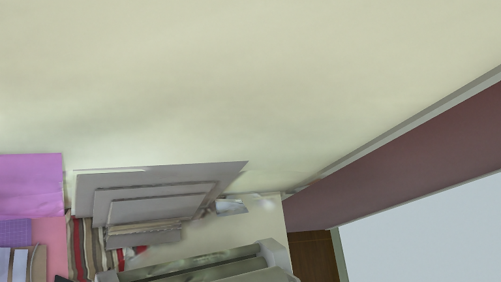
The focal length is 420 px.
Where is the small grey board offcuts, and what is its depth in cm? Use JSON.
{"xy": [146, 239], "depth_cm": 124.1}
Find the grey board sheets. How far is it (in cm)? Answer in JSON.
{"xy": [107, 178], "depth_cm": 98.9}
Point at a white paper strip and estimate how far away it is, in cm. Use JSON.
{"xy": [19, 263], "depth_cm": 110.8}
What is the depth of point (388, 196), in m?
1.85
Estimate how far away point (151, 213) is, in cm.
121.3
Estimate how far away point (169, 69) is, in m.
0.58
